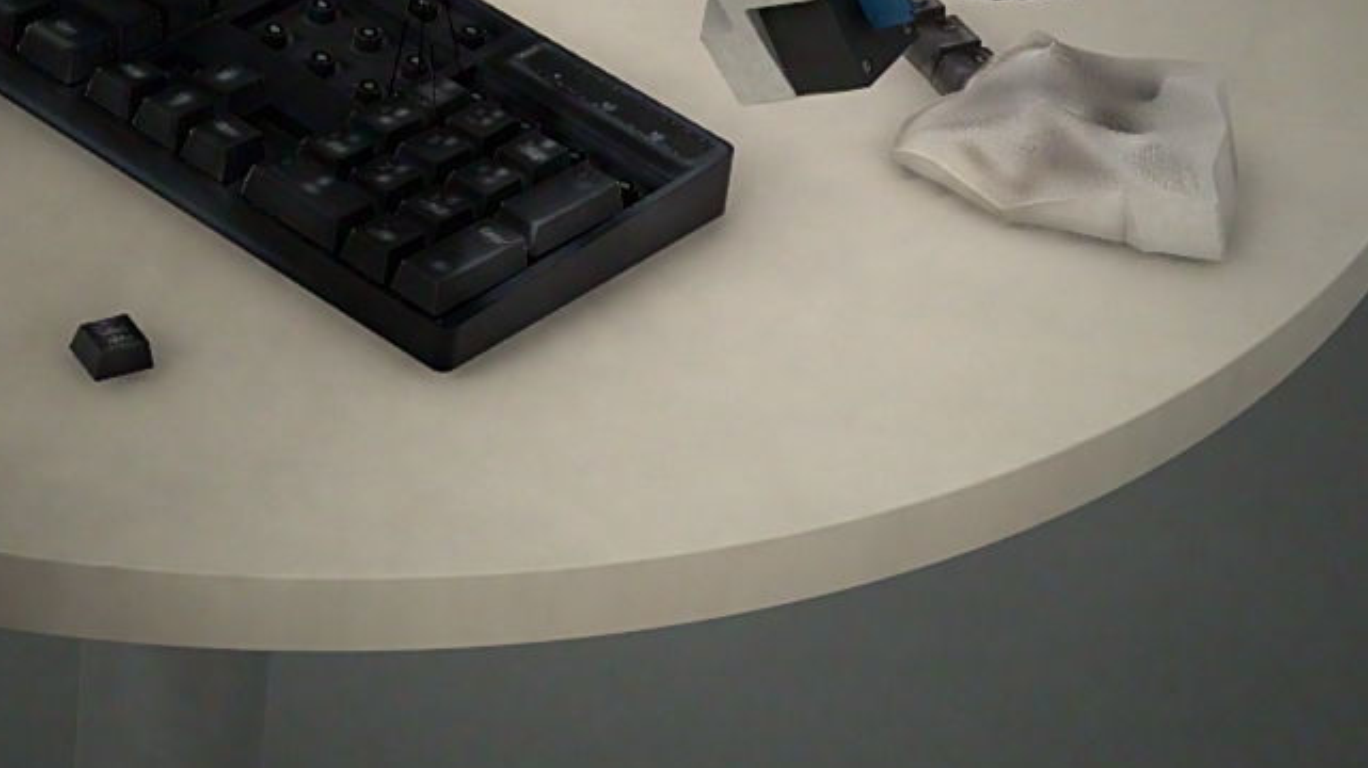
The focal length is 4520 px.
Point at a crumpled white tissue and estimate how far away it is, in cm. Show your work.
Pixel: (1172, 161)
Edges: (917, 108), (1237, 167)
Apparent span = sqrt((1237 - 917)^2 + (167 - 108)^2) = 325 px
Physical span ≈ 9.6 cm
Depth = focal length * physical span / apparent span = 4520 * 9.6 / 325 = 133.5 cm
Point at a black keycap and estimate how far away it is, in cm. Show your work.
Pixel: (126, 348)
Edges: (77, 356), (147, 338)
Apparent span = sqrt((147 - 77)^2 + (356 - 338)^2) = 72 px
Physical span ≈ 1.9 cm
Depth = focal length * physical span / apparent span = 4520 * 1.9 / 72 = 119.3 cm
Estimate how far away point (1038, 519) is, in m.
1.238
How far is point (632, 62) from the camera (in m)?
1.362
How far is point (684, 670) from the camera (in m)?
2.279
